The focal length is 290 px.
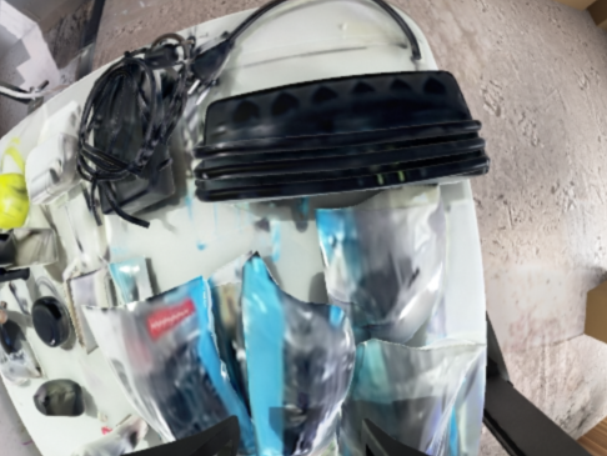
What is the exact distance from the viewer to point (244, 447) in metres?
0.16

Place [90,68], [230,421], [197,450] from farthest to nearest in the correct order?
[90,68]
[230,421]
[197,450]

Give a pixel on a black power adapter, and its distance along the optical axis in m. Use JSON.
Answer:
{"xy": [115, 129], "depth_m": 0.169}

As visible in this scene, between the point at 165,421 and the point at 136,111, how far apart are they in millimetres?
218

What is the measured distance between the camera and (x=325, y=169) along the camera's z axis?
0.504 ft

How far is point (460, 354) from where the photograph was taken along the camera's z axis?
152 mm

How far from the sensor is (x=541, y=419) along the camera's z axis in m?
0.38

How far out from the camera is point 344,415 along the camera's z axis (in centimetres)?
16.3

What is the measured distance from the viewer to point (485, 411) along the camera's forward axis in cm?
53.4

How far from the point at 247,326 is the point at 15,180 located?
12.95 inches

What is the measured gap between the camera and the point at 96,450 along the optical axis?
146 millimetres

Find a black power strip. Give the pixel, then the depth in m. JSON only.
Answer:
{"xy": [285, 155], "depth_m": 0.164}

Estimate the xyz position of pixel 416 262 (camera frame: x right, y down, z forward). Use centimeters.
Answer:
(7.8, 2.4, 18.6)

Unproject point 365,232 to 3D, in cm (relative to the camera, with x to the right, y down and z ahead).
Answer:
(4.1, 0.3, 18.6)

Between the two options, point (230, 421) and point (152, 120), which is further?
point (152, 120)

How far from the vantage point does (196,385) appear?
0.15 meters

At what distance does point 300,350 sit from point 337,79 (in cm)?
16.1

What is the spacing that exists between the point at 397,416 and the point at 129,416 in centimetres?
27.1

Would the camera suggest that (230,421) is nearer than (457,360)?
Yes
